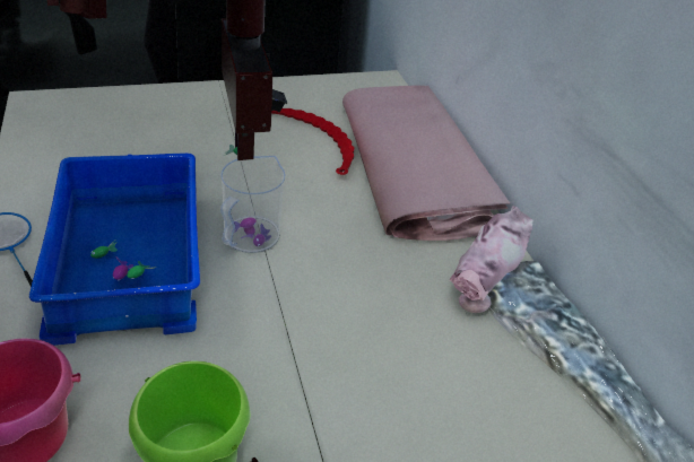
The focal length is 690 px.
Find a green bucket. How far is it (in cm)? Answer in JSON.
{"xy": [173, 415], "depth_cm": 77.5}
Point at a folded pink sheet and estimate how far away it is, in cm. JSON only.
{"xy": [431, 158], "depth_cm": 122.5}
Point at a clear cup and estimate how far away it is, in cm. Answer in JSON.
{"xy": [250, 199], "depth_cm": 98.4}
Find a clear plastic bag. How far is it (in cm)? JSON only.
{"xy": [523, 303], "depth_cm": 99.1}
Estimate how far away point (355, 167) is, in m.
1.26
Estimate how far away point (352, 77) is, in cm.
155.3
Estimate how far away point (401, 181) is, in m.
1.17
